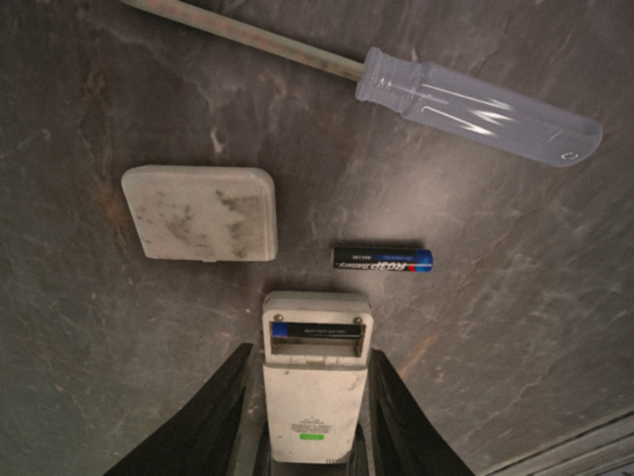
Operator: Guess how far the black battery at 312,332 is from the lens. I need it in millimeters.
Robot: 106 mm from the camera.
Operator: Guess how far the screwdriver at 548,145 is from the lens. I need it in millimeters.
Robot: 72 mm from the camera.
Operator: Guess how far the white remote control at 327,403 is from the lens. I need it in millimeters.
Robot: 127 mm from the camera.
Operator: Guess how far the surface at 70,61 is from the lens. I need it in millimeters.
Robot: 74 mm from the camera.
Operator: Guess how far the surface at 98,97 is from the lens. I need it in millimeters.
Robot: 79 mm from the camera.
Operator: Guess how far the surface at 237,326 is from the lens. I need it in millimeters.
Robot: 126 mm from the camera.
